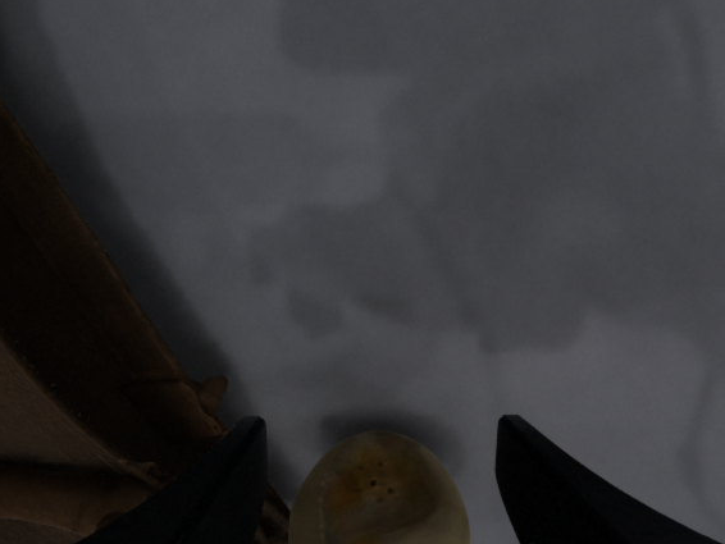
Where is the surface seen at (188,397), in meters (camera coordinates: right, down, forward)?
(-0.073, 0.053, 0.166)

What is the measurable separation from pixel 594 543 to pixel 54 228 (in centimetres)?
18.2

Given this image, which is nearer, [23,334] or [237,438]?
[237,438]

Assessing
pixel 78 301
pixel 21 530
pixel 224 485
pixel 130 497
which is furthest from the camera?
pixel 21 530

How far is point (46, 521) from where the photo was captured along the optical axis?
13.5 cm

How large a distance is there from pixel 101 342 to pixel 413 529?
145 mm

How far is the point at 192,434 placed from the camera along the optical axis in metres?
0.18

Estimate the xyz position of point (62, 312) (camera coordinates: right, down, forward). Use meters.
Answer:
(-0.125, 0.017, 0.163)

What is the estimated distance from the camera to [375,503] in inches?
5.96

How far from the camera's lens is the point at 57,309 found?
16.3cm

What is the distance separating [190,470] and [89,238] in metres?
0.10

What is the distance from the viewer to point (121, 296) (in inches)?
5.94

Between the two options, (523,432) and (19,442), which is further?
(19,442)

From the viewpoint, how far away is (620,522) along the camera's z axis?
68mm

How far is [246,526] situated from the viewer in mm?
98

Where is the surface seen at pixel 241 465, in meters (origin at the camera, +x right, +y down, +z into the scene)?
(-0.028, 0.045, 0.093)

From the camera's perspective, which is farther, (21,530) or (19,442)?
(21,530)

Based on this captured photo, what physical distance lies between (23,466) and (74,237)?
94 millimetres

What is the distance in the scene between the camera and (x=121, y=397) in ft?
0.59

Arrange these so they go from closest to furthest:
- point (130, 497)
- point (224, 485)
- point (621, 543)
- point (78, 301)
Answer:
point (621, 543)
point (224, 485)
point (130, 497)
point (78, 301)

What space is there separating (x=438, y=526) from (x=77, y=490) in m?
0.13

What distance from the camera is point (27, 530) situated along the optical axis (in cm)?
18.3

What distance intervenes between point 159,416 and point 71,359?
47 millimetres
